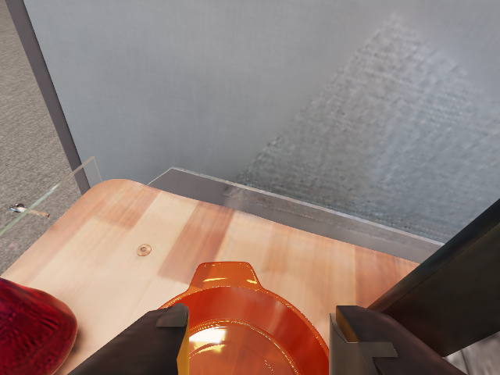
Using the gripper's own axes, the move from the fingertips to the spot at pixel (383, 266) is 8.8 cm to the right, 1.5 cm down and 11.5 cm forward.
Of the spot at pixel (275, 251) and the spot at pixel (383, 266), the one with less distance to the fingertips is the spot at pixel (275, 251).
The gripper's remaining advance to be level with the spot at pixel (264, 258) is 10.8 cm.
